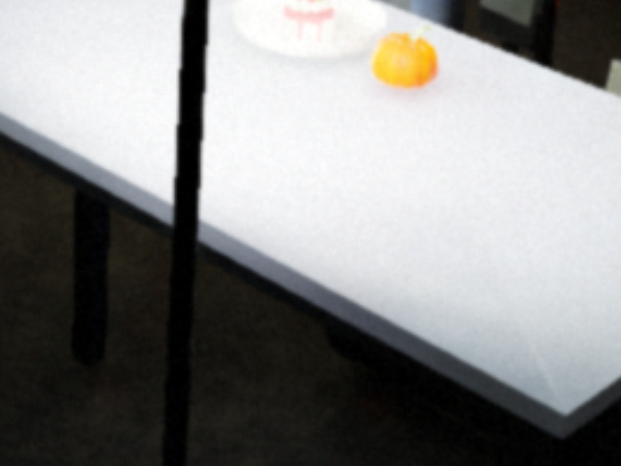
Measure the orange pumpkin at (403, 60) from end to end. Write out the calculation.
Actual size ≈ 8.0 cm
Endpoints: (370, 69), (436, 53)
Size in pixels = √((436 − 370)² + (69 − 53)²) = 68 px
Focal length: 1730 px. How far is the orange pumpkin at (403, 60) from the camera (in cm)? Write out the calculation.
Depth = focal length × actual size / size in pixels = 1730 × 8.0 / 68 = 203.5 cm
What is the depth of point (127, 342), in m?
2.880
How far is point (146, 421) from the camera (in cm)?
268.0
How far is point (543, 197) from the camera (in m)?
1.815
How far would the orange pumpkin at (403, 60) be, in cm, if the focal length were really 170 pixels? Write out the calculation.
Depth = focal length × actual size / size in pixels = 170 × 8.0 / 68 = 20.0 cm
